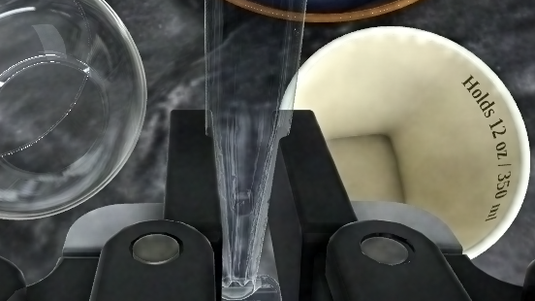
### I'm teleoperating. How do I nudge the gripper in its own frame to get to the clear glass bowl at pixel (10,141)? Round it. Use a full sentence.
It's 0.11 meters to the left, 0.10 meters down and 0.22 meters forward in the gripper's frame.

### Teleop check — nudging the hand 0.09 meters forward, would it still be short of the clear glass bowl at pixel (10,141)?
Yes

